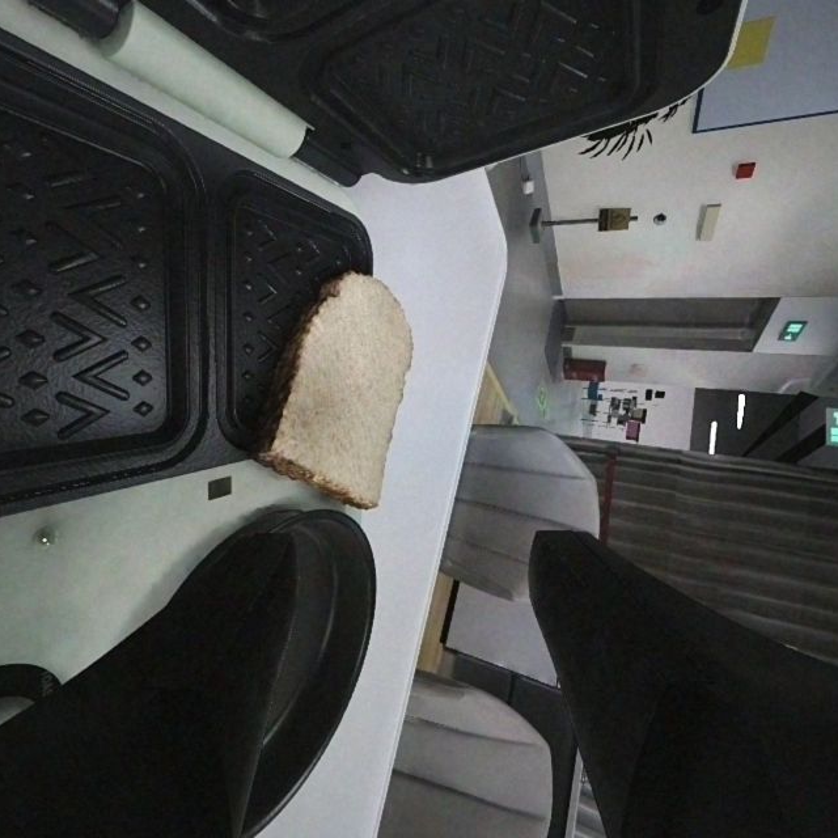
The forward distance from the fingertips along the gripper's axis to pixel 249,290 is 0.124 m.
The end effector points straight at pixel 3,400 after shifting 0.123 m left and 0.036 m up.
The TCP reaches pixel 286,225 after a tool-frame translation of 0.060 m left, 0.095 m up and 0.152 m forward.
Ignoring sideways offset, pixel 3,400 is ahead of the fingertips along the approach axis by 0.035 m.
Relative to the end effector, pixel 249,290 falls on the left.
